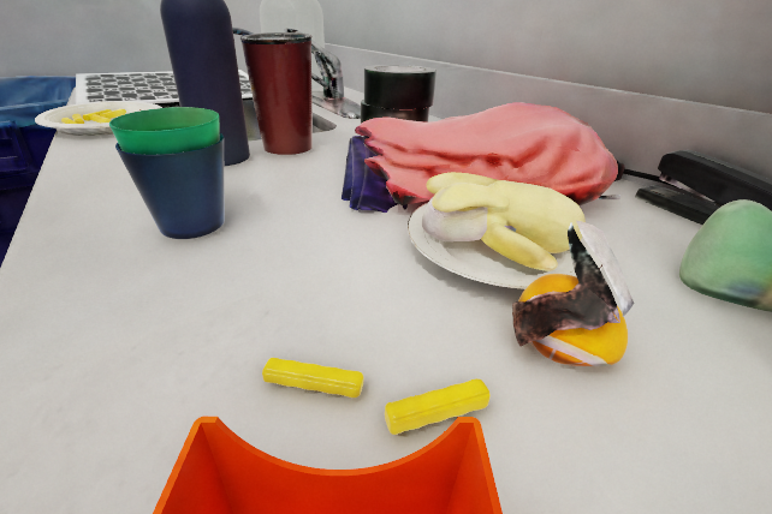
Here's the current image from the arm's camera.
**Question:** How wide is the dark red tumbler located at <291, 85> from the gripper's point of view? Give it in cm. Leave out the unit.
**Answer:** 8

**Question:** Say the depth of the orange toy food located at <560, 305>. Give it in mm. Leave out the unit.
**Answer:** 209

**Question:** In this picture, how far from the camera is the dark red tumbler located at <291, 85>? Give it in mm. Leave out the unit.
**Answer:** 493

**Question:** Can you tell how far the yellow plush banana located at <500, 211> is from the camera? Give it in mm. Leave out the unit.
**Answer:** 295

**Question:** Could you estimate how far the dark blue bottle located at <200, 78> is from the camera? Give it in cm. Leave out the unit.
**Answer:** 44

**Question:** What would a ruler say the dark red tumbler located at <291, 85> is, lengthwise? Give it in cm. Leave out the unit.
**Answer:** 14

